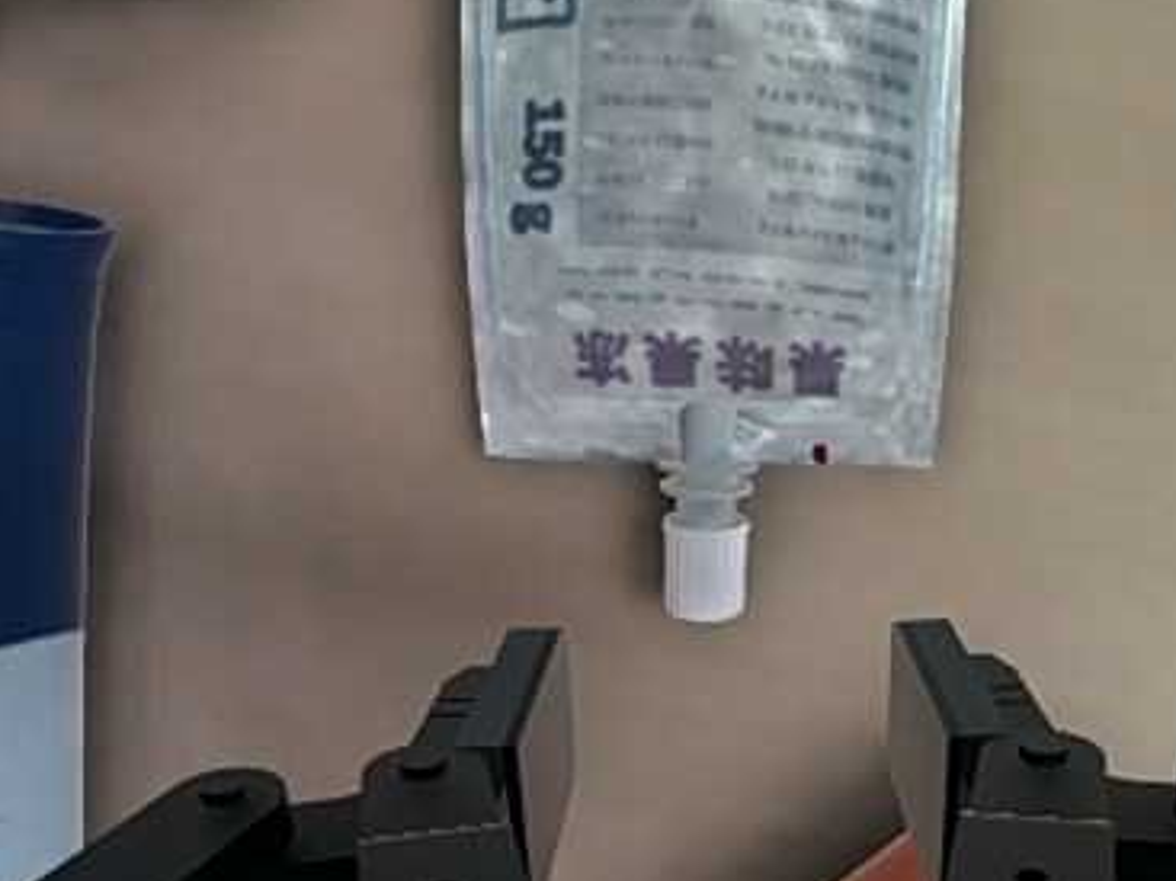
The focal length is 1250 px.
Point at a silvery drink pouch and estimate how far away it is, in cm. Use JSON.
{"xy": [789, 168], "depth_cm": 18.7}
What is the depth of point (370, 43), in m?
0.20
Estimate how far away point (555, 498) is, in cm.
22.5
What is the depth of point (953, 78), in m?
0.20
